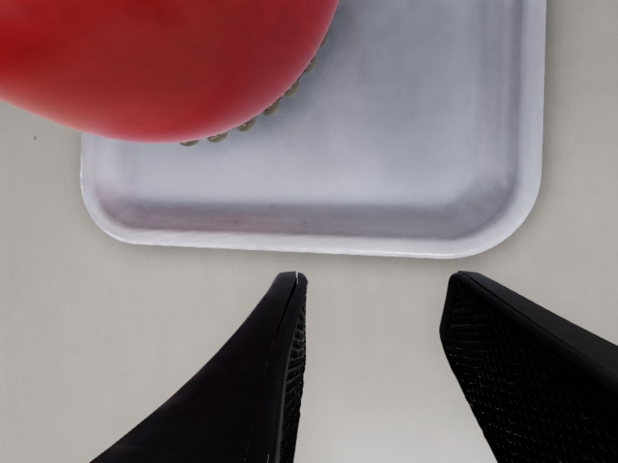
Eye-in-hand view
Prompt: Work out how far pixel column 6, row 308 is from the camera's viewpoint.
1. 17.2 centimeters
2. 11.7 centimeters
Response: 1.

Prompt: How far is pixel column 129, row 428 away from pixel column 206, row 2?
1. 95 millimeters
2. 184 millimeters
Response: 2.

